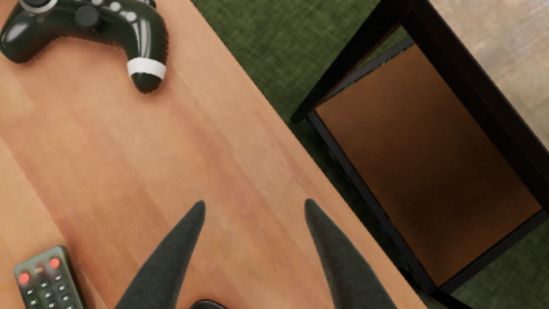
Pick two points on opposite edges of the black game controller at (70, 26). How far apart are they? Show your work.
Real size ~ 14.6 cm
Edge pixels: (10, 12), (168, 50)
Size in the image = sqrt((168 - 10)**2 + (50 - 12)**2) = 163 px
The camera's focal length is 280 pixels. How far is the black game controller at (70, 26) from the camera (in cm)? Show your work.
Depth = focal length * real size / size in the image = 280 * 14.6 / 163 = 25.1 cm
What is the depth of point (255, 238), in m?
0.262
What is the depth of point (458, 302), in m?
0.499
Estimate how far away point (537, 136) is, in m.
0.186
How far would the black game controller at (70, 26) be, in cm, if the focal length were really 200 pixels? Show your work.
Depth = focal length * real size / size in the image = 200 * 14.6 / 163 = 17.9 cm
